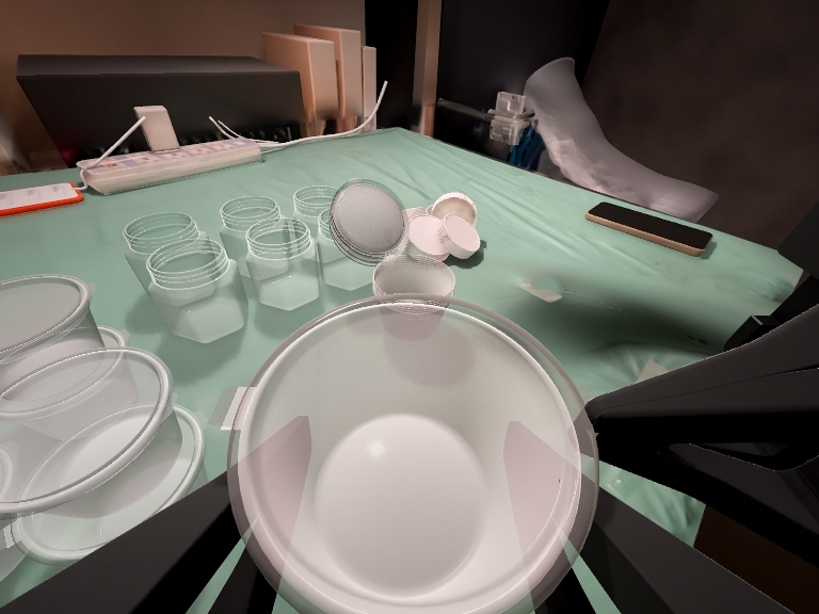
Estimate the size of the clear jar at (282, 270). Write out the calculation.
Physical size ≈ 8.7 cm
Edge pixels: (276, 217), (287, 310)
Size in the image = sqrt((287 - 276)^2 + (310 - 217)^2) = 94 px
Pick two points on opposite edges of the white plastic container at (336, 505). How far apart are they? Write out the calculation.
Physical size ≈ 6.8 cm
Edge pixels: (227, 453), (598, 453)
Size in the image = 598 - 227 = 371 px
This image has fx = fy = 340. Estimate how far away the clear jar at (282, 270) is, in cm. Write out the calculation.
Depth = focal length * physical size / size in the image = 340 * 8.7 / 94 = 31.5 cm
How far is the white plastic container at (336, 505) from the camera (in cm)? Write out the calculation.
Depth = focal length * physical size / size in the image = 340 * 6.8 / 371 = 6.2 cm
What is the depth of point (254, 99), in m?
0.68
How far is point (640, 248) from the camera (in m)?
0.46
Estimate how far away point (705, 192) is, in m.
0.72
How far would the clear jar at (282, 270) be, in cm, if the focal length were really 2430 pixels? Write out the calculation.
Depth = focal length * physical size / size in the image = 2430 * 8.7 / 94 = 224.9 cm
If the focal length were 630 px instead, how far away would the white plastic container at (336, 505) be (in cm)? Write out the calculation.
Depth = focal length * physical size / size in the image = 630 * 6.8 / 371 = 11.5 cm
